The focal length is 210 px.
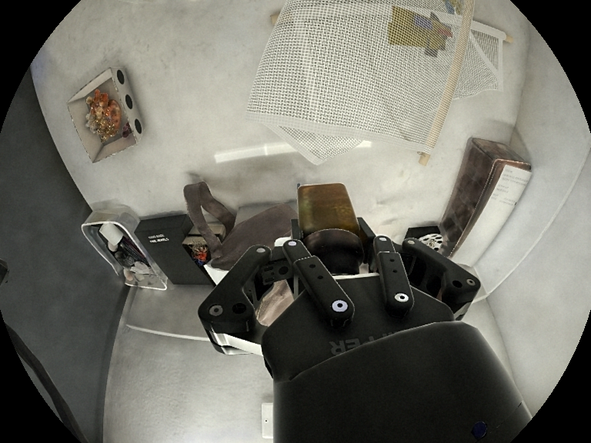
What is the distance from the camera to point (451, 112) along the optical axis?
0.694 feet

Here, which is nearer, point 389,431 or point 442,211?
point 389,431

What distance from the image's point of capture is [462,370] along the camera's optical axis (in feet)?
0.083

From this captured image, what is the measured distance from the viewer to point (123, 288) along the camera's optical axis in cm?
39.4

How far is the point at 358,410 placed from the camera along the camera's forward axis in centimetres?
2.7

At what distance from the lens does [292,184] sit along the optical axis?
29.4cm

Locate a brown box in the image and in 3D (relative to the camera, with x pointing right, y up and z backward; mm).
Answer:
(489, 154), at (271, 94, -198)

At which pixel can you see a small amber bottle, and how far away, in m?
(317, 205), 0.157 m

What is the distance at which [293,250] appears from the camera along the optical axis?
0.116 meters

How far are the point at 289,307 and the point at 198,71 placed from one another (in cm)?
24.7

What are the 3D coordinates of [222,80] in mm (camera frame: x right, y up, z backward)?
(-81, 156, -189)

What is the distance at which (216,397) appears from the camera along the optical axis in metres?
0.269

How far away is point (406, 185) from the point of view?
0.986 feet

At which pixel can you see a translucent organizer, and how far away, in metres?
(107, 217), 0.278 metres

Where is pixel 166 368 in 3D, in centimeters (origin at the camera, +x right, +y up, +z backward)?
(-26.1, -29.7, -30.2)

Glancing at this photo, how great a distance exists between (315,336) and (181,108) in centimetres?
26.7

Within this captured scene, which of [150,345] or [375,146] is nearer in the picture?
[375,146]

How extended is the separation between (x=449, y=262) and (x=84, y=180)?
0.512 meters

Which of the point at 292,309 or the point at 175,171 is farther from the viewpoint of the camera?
the point at 175,171

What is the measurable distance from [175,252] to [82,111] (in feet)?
0.952
